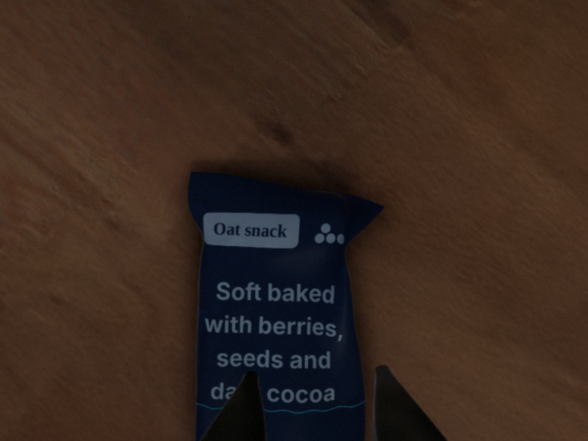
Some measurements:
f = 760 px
The z-distance from the camera to pixel [494, 24] is 26.1 cm.
The estimated depth of pixel [437, 74] from the camera is 26.1 cm.
Relative to the camera, pixel [541, 217] sits at a depth of 26.1 cm.
The distance between the lens and pixel [290, 49] is 26.0 cm.
The estimated depth of pixel [435, 29] from the camera is 26.1 cm.
The estimated depth of pixel [5, 398] from the camera is 26.0 cm.
Pixel [435, 29] and pixel [437, 74] are 1.6 cm apart.
